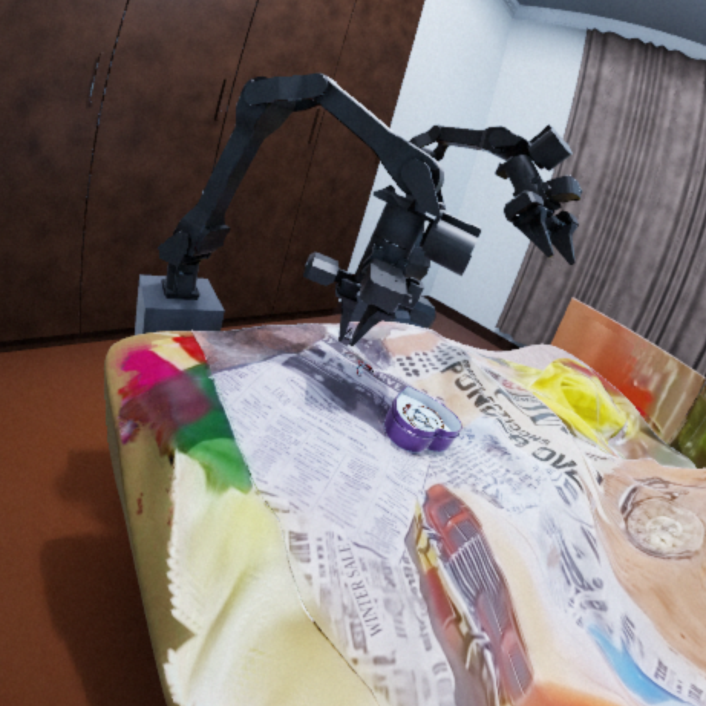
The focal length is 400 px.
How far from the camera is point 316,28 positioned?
1.292 meters

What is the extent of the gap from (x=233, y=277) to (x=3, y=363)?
3.482 ft

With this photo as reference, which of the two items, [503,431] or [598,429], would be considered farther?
[598,429]

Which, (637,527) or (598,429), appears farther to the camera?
(598,429)

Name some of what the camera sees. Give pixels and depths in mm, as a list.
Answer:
- purple heart-shaped box (406,441): 491 mm

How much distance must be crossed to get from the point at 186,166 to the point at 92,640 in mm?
1497

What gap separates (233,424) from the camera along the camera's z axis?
0.427m

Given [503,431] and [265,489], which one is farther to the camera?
[503,431]

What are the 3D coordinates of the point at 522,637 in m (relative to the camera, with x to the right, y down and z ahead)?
(0.183, 0.292, 0.315)

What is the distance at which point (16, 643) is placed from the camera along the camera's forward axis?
1.399 feet

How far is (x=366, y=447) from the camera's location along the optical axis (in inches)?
18.27

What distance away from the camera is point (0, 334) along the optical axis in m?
1.039

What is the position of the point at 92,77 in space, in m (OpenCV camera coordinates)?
(-0.801, -0.874, 0.849)

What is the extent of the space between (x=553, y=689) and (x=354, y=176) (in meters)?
2.079

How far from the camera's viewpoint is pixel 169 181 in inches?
49.71

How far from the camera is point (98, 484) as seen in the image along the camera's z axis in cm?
86.6

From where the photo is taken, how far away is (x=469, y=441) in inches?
21.59

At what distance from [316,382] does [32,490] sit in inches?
33.45
